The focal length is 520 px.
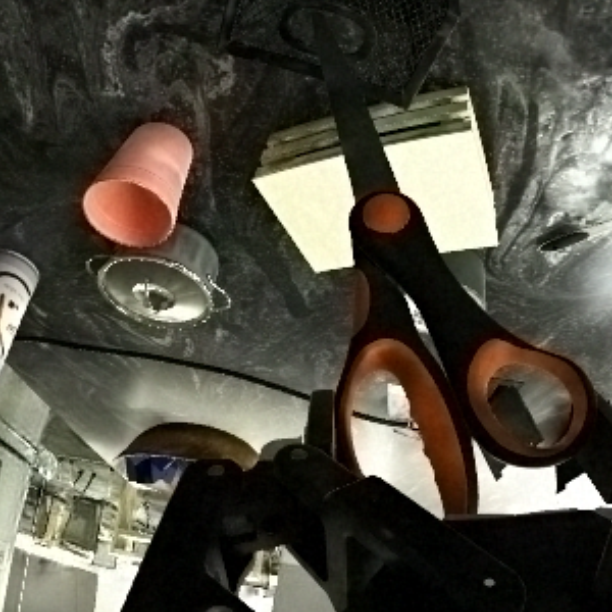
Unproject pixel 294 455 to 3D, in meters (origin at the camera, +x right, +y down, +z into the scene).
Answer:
(-0.003, 0.033, 0.112)

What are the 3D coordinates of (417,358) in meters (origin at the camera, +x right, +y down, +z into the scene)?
(0.032, 0.015, 0.145)

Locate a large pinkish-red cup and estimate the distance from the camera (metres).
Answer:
[147, 219], 0.423 metres

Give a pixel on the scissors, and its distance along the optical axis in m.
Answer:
(384, 331), 0.150 m

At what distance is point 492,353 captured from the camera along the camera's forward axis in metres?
0.142

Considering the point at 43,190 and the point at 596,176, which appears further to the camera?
the point at 43,190

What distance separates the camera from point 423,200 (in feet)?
1.190

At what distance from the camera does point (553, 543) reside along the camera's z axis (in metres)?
0.079

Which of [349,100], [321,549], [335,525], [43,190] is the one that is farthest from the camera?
[43,190]

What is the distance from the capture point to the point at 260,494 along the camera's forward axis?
0.356ft

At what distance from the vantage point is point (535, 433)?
64.2cm

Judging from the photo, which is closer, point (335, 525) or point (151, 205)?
point (335, 525)

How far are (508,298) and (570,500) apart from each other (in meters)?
0.851

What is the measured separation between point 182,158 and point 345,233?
0.143 meters

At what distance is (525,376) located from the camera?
64.8 centimetres

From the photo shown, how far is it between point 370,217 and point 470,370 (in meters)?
0.057

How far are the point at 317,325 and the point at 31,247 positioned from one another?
0.357 meters

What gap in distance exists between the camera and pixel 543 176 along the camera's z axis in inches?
15.28

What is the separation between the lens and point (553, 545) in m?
0.078
